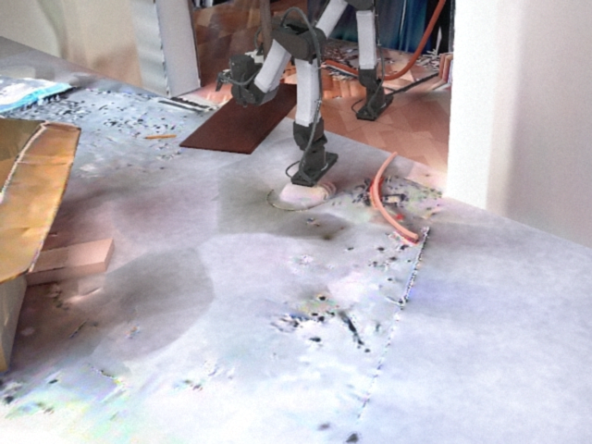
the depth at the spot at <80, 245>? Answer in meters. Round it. 1.9m
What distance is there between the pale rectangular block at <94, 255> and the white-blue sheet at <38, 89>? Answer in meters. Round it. 1.3m
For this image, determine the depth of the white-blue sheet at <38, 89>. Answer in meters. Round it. 2.9m
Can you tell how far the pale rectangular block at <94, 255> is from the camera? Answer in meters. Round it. 1.9m
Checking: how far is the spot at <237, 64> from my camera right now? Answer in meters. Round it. 2.2m
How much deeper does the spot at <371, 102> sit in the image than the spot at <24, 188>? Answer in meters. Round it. 0.8m
